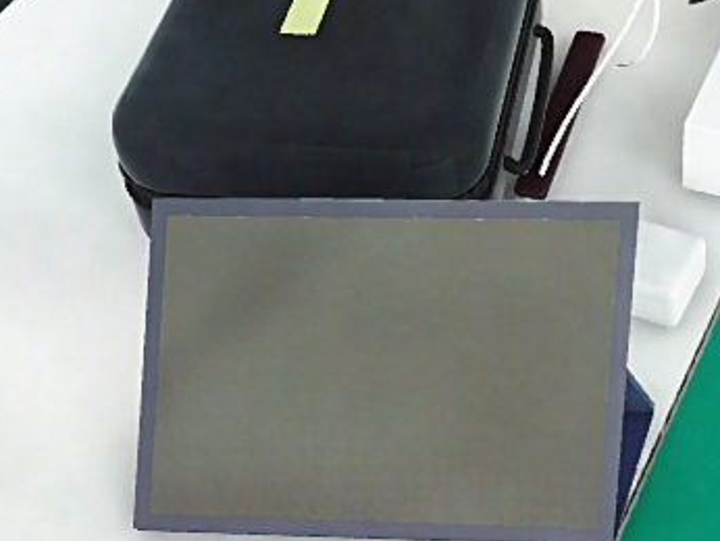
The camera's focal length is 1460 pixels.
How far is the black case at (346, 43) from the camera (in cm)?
85.4
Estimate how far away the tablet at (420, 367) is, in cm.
66.6
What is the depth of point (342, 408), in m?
0.660
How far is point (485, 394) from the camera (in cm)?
65.2
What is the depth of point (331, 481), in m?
0.662
